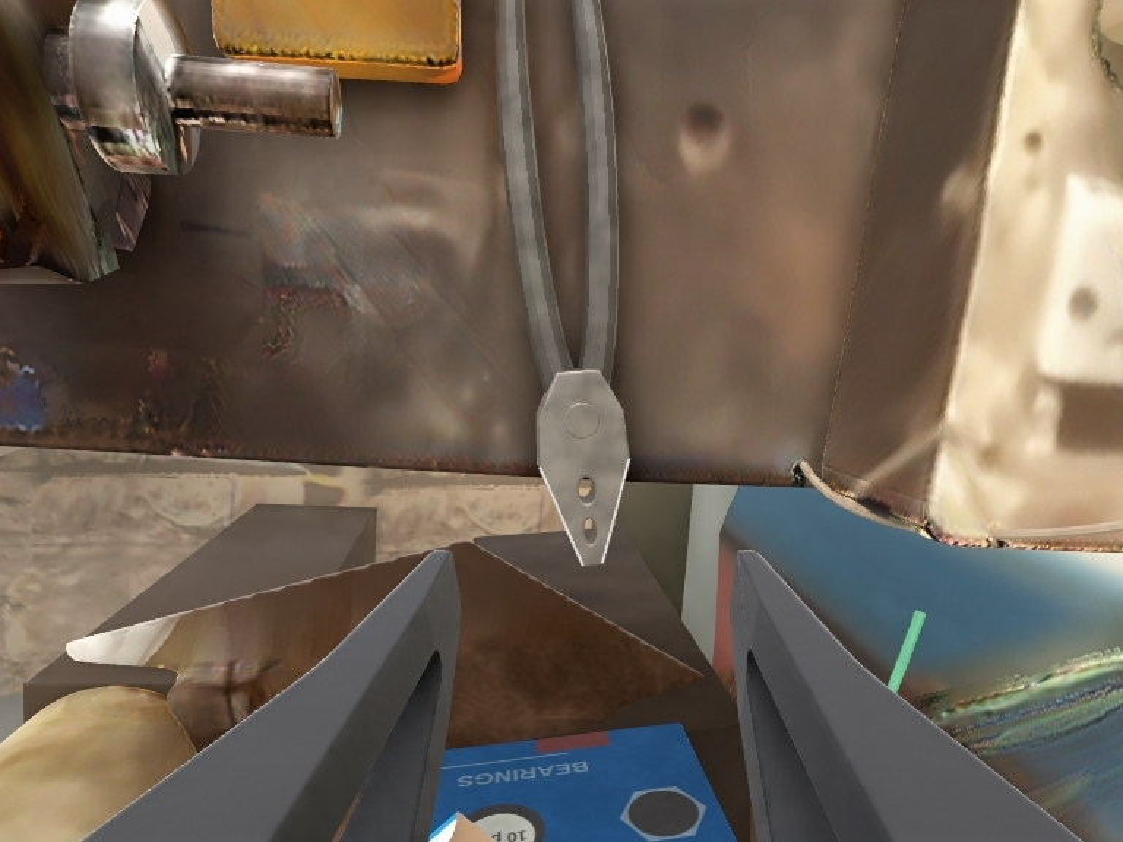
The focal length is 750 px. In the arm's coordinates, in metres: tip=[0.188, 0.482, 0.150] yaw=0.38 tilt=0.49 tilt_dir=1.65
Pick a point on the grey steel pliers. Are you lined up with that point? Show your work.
Grey steel pliers: at (572, 414)
Where the gripper would land: (549, 469)
Error right in the image ≈ 0.006 m
Error up in the image ≈ 0.016 m
Image right, in the arm's axes = (cos(yaw), sin(yaw)) = (cos(0.38), sin(0.38)) = (0.929, 0.371)
Image up, in the arm's axes = (-sin(yaw), cos(yaw)) = (-0.371, 0.929)
Move = error right * image right + error up * image up = 0.006 * (0.929, 0.371) + 0.016 * (-0.371, 0.929) = (0.000, 0.017) m
Target = tip + move = (0.188, 0.482) + (0.000, 0.017) = (0.188, 0.499) m
Distance to move = sqrt(0.000^2 + 0.017^2) = 0.017 m
Lined up (within 0.02 m)? 0.017 < 0.02, so yes
